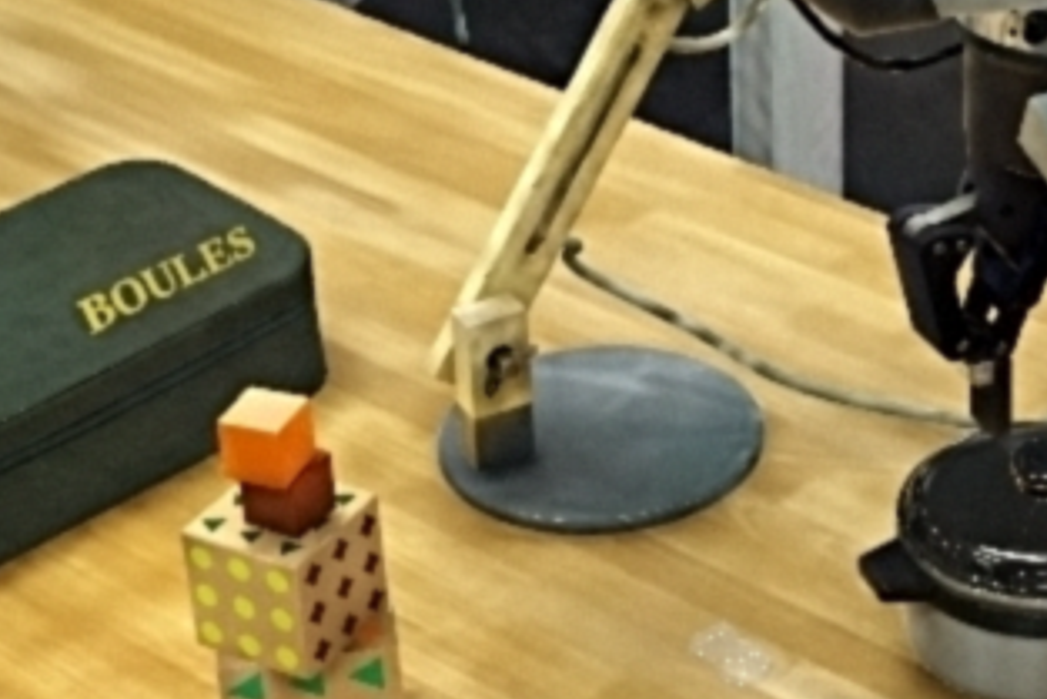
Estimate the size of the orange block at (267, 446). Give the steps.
Actual span ≈ 3.6 cm
Endpoints: (267, 392), (267, 487)
Apparent span = 487 − 392 = 95 px
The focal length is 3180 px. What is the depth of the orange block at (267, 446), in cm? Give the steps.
Distance from the camera = focal length × actual span ÷ apparent span = 3180 × 3.6 ÷ 95 = 120.5 cm
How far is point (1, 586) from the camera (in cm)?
137.5
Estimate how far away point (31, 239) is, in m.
1.493
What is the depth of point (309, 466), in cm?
118.6
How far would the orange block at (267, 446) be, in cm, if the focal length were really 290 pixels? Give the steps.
Distance from the camera = focal length × actual span ÷ apparent span = 290 × 3.6 ÷ 95 = 11.0 cm
